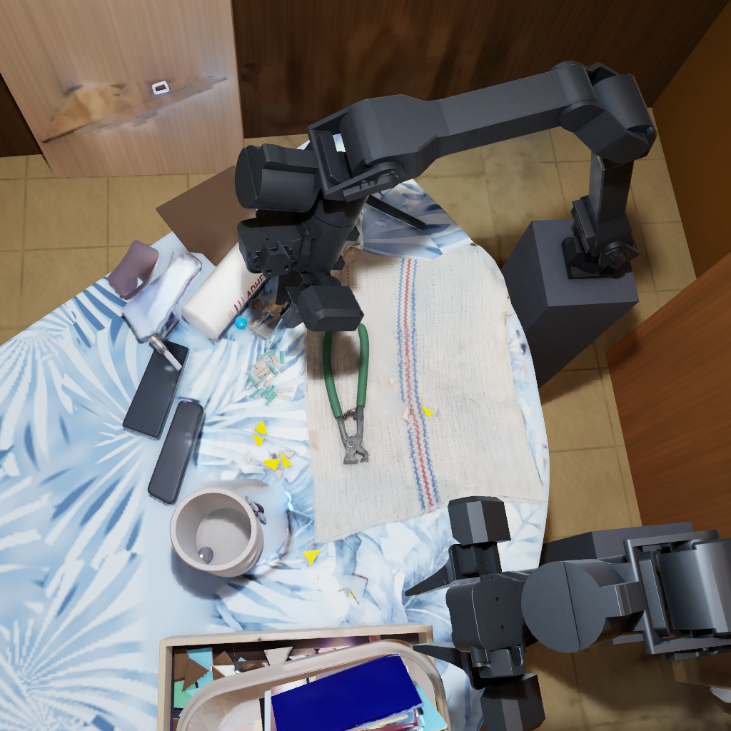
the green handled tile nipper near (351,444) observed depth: 94.8 centimeters
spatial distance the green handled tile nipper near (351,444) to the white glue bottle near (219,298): 25.5 centimeters
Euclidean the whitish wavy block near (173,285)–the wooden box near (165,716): 51.6 centimeters
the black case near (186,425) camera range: 93.7 centimeters
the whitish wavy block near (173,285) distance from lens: 97.1 centimeters
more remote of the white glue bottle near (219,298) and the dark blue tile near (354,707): the white glue bottle
